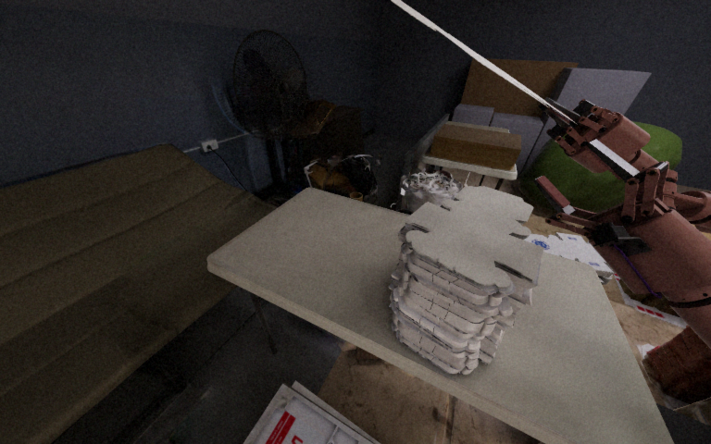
Which one is more in the foreground, the point at (x=247, y=65) or the point at (x=693, y=206)?
It looks like the point at (x=693, y=206) is nearer.
Is it more than 60 cm from the camera to the point at (x=547, y=267)? Answer yes or no.
yes
Check whether the distance from the camera to the white cardboard blank near (x=485, y=230) is below 30 cm. Answer yes or no.
no
How far does the point at (x=545, y=290) lie from the point of view of this shot (cm)? No need to be exact.
That's 74 cm.
Please report the distance between the lens and the point at (x=682, y=334). [cm] No need to be exact.
The camera is 114 cm from the point at (x=682, y=334).
I'd like to know the distance between the white cardboard blank near (x=485, y=230) and the point at (x=545, y=290). [cm] No need to be exact.
It's about 43 cm.
i need the depth for the point at (x=19, y=196)
[cm] No need to be exact.
The depth is 105 cm.
